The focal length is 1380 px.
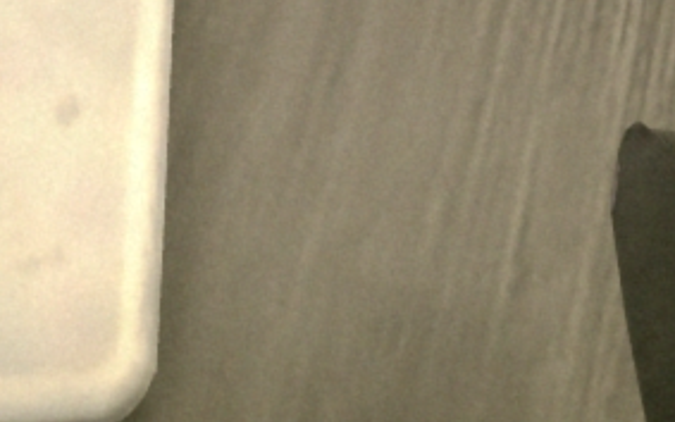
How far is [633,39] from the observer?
20.8 cm

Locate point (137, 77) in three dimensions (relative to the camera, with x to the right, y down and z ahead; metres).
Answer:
(-0.027, -0.018, 0.183)

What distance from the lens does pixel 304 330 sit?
0.191 meters

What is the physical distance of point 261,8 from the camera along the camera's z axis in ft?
0.680

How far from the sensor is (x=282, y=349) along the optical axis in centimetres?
19.0

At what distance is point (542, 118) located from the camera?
0.666 feet

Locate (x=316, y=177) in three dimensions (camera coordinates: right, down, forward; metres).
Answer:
(-0.003, -0.005, 0.198)

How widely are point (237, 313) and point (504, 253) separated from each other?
3.9cm

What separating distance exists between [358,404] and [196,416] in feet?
0.072

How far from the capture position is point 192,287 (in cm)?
19.2

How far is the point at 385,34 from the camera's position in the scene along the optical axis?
0.677 ft

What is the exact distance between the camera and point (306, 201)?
0.647ft

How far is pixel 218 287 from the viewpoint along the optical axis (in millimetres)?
192

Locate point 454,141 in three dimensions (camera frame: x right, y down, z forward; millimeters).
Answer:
(17, -10, 201)

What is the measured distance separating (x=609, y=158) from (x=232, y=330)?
0.060 meters

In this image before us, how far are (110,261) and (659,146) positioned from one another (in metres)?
0.073

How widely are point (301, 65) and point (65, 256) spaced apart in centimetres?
5.0

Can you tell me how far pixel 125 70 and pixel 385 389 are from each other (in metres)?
0.056
